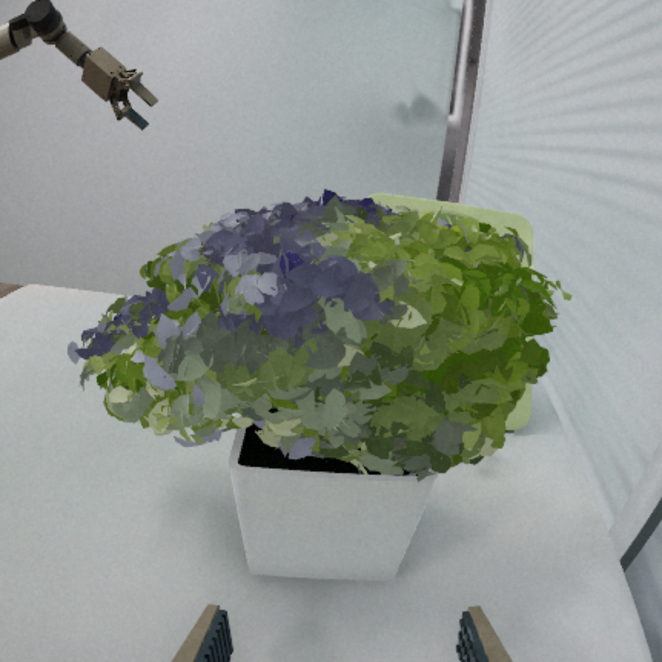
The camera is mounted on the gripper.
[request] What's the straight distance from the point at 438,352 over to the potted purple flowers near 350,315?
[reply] about 29 mm
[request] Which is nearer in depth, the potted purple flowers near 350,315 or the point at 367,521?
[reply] the potted purple flowers near 350,315
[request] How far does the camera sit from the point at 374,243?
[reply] about 152 mm
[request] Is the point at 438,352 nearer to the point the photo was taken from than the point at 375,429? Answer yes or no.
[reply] yes
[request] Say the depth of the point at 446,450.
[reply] about 145 mm
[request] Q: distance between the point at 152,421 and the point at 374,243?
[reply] about 99 mm
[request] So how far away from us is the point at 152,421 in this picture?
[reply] about 149 mm
